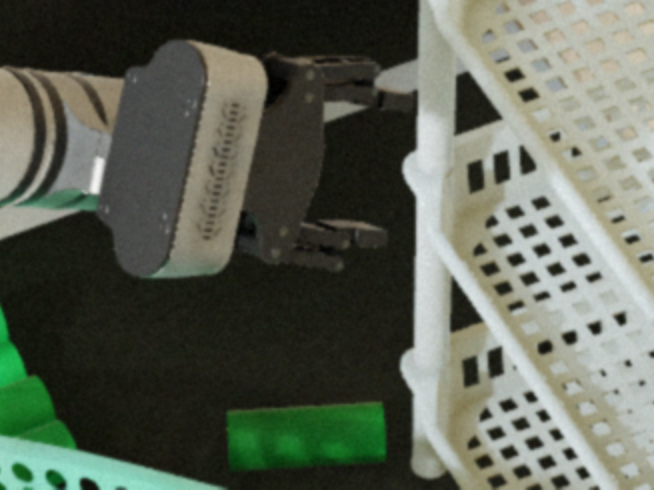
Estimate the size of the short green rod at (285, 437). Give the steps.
Real span ≈ 8.0 cm
Endpoints: (228, 441), (385, 431)
Apparent span = √((385 - 228)² + (441 - 431)²) = 157 px
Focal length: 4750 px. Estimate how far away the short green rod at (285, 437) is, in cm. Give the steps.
Depth = focal length × real span / apparent span = 4750 × 8.0 / 157 = 242.0 cm
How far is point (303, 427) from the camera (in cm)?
239.8
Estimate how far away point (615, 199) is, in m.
2.102
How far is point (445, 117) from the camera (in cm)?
223.1
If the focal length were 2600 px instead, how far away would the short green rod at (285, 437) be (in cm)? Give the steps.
Depth = focal length × real span / apparent span = 2600 × 8.0 / 157 = 132.5 cm
